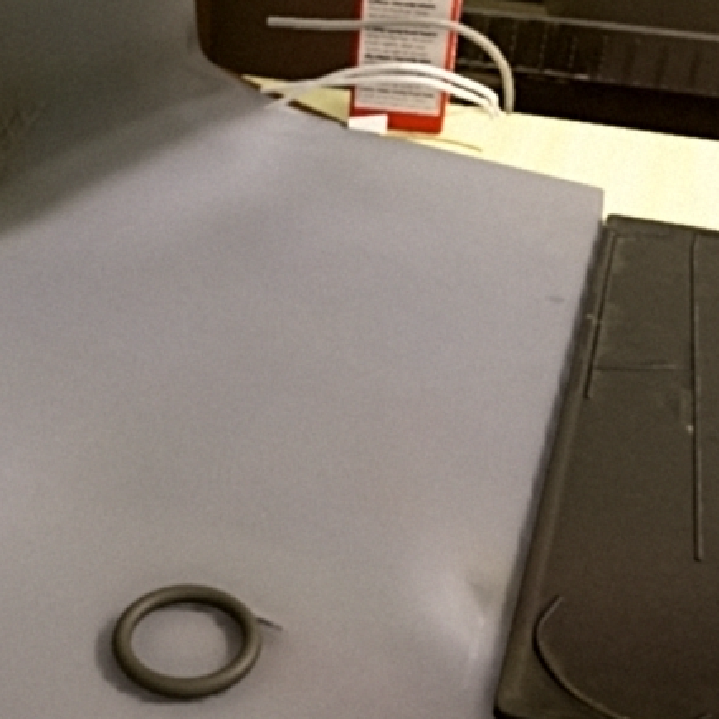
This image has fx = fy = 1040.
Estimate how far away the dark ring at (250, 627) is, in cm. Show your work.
Real size ≈ 3.8 cm
Edges: (111, 642), (262, 642)
Size in the image = 262 − 111 = 151 px
Depth = focal length × real size ÷ size in the image = 1040 × 3.8 ÷ 151 = 26.2 cm
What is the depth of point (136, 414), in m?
0.358
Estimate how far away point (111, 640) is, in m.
0.264
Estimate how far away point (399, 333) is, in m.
0.420
